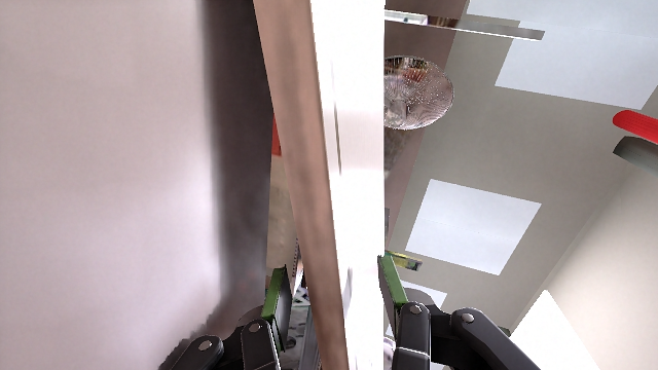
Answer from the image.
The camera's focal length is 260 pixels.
Query: Compute the lateral displacement of the spot at (349, 16) from the center of the fingertips. Measure in cm.
Result: right by 0.7 cm
Query: how far to the spot at (260, 176) from the fingertips
A) 12.9 cm B) 7.2 cm
Result: B)
Query: Estimate the vertical offset, in the end effector's frame, from the end-effector axis to the spot at (349, 16).
A) down by 13.8 cm B) up by 13.8 cm
Result: B)
